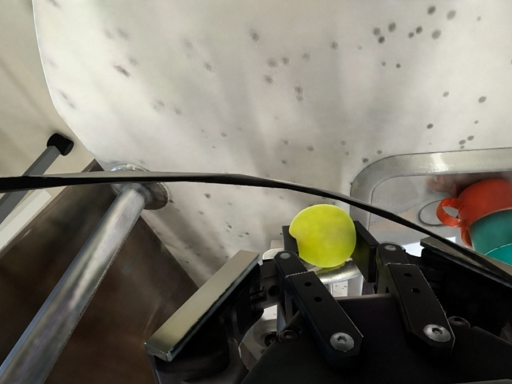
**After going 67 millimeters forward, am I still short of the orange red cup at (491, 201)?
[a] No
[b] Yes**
[a]

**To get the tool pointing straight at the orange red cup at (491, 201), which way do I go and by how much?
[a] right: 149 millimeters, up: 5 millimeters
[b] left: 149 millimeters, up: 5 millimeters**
[a]

